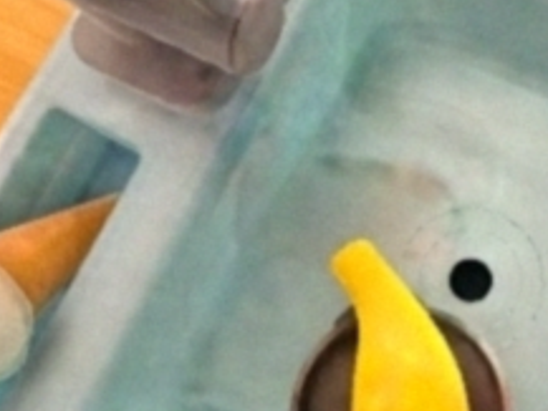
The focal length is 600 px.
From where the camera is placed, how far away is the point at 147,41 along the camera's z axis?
20.5cm

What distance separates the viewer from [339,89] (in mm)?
254

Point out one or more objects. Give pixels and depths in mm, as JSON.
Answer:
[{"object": "gray faucet knob", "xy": [258, 31], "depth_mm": 164}]

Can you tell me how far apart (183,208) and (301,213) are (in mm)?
59

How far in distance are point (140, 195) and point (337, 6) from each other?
3.82 inches

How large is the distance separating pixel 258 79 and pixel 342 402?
10.9 centimetres

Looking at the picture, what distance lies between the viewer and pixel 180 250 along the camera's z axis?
0.213m

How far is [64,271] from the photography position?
0.217 metres

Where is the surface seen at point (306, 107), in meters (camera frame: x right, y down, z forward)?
(0.015, -0.039, 0.240)

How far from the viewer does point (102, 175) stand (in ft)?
0.850

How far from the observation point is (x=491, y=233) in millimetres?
235

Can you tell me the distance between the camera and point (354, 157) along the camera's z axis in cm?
25.3

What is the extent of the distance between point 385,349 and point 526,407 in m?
0.099

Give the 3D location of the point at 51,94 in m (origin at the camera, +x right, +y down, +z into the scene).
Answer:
(-0.067, -0.037, 0.225)

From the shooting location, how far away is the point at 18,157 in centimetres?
22.5
